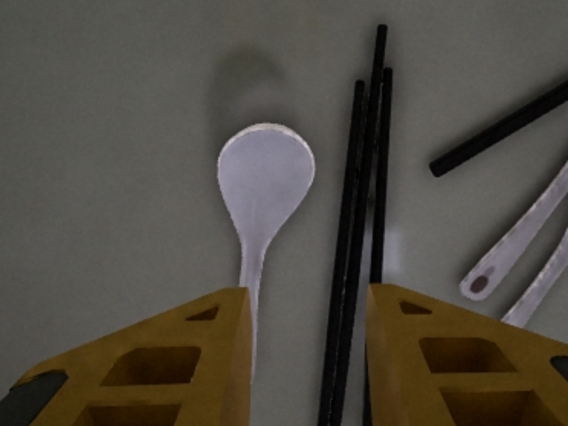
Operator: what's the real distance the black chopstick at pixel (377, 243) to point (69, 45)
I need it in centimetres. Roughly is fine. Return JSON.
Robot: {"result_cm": 16}
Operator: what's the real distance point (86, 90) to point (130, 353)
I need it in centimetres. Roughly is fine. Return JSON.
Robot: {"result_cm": 16}
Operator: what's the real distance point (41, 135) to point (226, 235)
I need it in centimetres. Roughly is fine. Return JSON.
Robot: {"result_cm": 9}
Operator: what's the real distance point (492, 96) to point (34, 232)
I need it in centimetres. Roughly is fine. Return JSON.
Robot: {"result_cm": 22}
